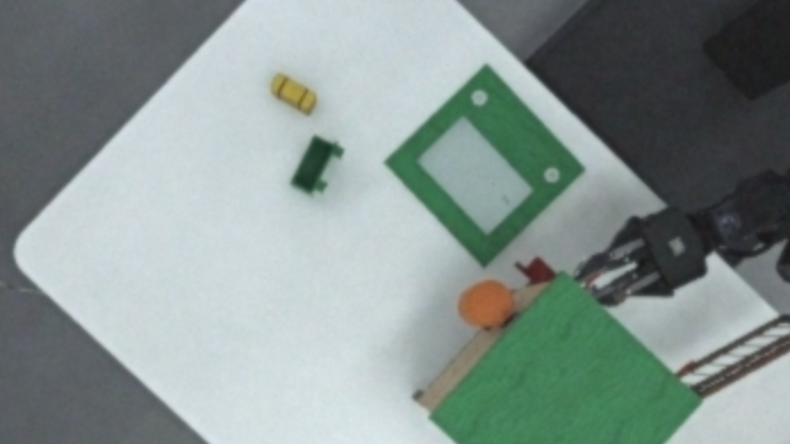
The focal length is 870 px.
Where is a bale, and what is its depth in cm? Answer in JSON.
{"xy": [303, 99], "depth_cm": 99.8}
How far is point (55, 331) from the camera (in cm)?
178.9
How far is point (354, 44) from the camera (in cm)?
103.8
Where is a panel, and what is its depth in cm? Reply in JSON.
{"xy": [476, 190], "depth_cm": 104.4}
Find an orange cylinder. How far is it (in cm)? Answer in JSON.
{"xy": [483, 303], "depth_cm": 86.6}
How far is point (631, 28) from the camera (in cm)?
164.0
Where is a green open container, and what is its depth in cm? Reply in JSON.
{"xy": [322, 160], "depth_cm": 103.3}
